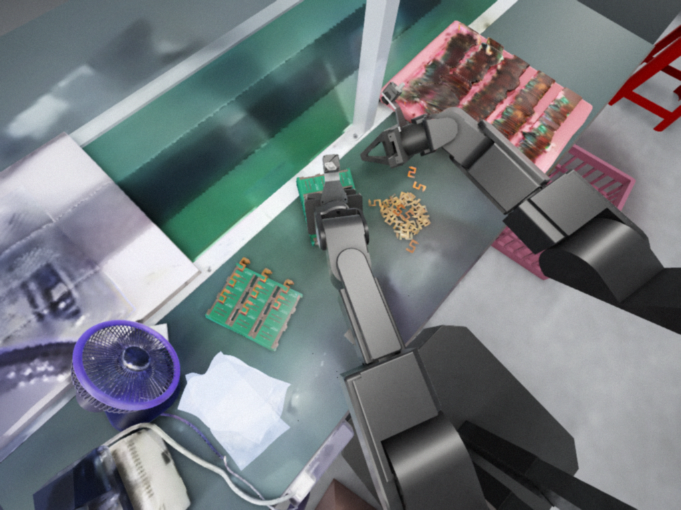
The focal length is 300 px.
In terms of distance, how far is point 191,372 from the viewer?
53.5 centimetres

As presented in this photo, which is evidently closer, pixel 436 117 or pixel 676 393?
pixel 436 117

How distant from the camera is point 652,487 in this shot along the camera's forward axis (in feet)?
3.83

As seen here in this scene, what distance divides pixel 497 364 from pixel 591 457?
0.64 meters

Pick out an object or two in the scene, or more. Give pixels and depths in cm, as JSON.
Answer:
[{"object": "purple desk fan", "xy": [105, 376], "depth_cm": 38.1}, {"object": "white crumpled sheet", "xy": [245, 425], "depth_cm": 51.1}, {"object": "white board", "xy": [86, 206], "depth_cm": 60.1}, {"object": "white rail", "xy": [259, 222], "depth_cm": 62.5}, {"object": "grey post", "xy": [366, 100], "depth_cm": 61.4}, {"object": "pink plastic crate", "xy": [621, 198], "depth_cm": 124.1}]

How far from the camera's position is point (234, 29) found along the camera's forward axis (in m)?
0.79

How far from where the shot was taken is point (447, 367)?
1.03 m

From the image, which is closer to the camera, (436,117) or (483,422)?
(436,117)

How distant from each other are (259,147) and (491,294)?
120.4 cm

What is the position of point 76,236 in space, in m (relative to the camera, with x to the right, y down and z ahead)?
(-0.517, -0.036, 0.580)

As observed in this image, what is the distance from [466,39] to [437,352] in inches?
36.92

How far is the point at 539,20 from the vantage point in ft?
2.81

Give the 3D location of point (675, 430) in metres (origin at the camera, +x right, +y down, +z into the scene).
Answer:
(1.395, 0.733, 1.234)

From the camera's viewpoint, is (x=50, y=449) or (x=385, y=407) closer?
(x=385, y=407)

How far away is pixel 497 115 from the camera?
70.0 centimetres

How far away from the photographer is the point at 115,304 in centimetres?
54.1

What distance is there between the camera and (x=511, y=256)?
4.641 ft

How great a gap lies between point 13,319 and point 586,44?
1.48m
